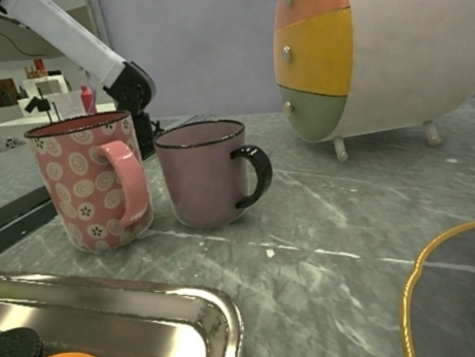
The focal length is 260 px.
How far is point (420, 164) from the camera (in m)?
0.31
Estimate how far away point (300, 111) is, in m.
0.38
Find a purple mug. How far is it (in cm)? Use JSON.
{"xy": [201, 155], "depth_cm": 21.6}
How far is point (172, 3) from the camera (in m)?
0.70
